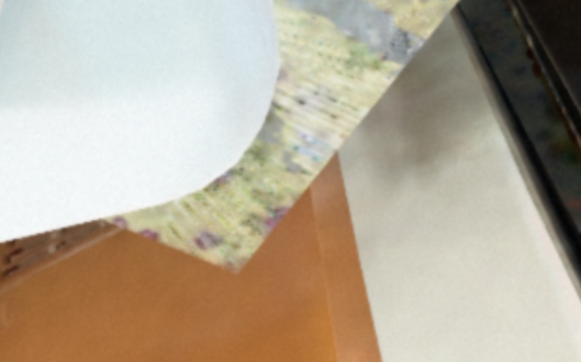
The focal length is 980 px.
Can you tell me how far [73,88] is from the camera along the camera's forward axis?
151mm

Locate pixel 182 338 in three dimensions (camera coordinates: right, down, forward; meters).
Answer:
(-0.106, 0.155, 0.959)

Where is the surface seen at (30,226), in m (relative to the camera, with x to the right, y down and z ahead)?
(-0.046, 0.008, 0.170)

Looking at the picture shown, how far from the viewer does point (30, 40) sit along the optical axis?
145 mm

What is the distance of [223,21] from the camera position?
149 mm

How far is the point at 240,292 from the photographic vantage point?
0.96 m

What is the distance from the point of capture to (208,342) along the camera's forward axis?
936 millimetres

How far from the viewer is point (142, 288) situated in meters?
1.05

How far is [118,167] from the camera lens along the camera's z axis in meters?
0.16

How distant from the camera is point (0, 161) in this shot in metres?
0.16

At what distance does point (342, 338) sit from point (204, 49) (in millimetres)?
675

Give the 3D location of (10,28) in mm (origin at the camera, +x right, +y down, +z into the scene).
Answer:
(-42, -23, 144)

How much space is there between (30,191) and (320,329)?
0.73 meters

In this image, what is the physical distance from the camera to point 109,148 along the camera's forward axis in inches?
6.25
